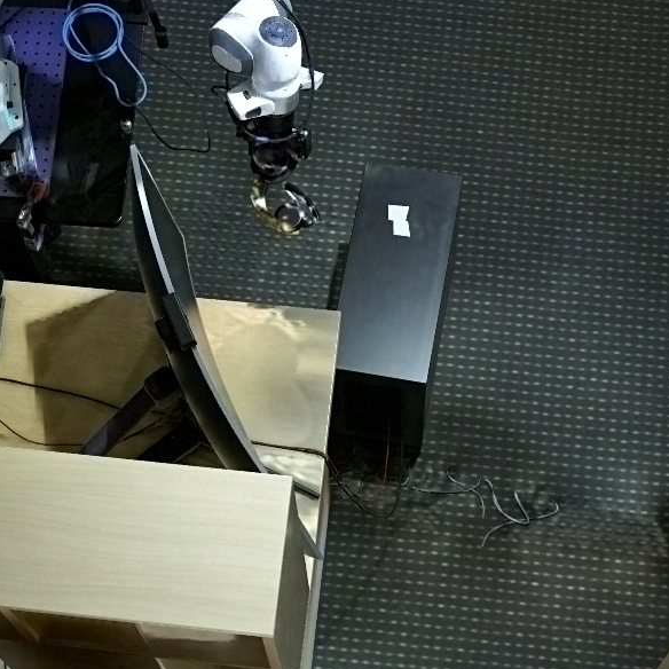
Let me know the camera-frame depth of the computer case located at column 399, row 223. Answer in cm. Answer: 413
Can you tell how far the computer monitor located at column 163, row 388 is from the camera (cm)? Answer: 328
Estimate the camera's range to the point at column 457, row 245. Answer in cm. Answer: 462
